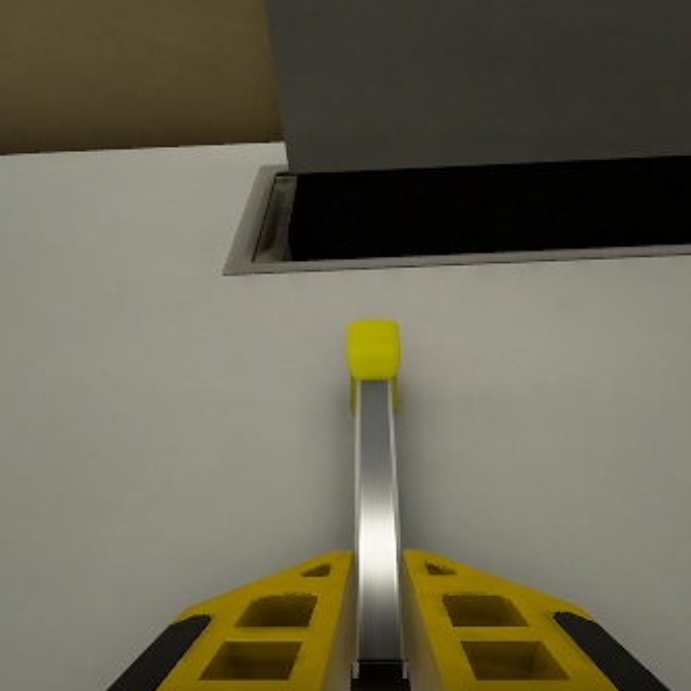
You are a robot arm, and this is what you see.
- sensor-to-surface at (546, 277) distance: 18.7 centimeters
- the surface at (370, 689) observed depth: 7.4 centimeters
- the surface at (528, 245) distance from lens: 32.8 centimeters
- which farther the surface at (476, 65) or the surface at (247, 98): the surface at (247, 98)
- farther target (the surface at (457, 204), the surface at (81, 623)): the surface at (457, 204)
